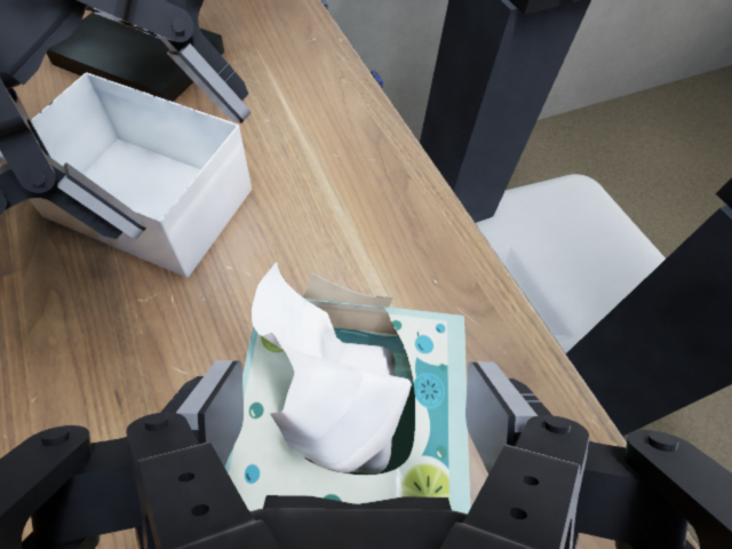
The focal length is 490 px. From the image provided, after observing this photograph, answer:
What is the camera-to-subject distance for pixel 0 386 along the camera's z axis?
0.355m

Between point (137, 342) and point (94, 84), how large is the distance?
0.240m

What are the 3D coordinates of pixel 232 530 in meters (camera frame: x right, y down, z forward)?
(-0.017, 0.033, 0.062)

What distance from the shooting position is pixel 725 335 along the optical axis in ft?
1.751

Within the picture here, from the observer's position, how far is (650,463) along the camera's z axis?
0.093 metres

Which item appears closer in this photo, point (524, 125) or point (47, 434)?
point (47, 434)

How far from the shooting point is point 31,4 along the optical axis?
15.9 cm

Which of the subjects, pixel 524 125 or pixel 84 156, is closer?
pixel 84 156

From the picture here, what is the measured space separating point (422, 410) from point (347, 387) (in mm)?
48

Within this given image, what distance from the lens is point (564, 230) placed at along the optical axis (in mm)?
1114

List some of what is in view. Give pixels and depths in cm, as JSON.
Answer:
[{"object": "white tissue", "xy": [326, 427], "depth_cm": 19.9}]

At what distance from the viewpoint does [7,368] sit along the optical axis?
36.2cm

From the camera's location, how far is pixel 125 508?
0.318 feet

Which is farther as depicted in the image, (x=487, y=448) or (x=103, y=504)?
(x=487, y=448)

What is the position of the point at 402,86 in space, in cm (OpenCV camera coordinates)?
(10.4, -55.3, 145.2)

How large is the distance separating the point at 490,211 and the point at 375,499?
95.0 cm

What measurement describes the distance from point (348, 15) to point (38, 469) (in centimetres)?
129.5

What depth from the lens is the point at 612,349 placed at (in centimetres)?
70.0
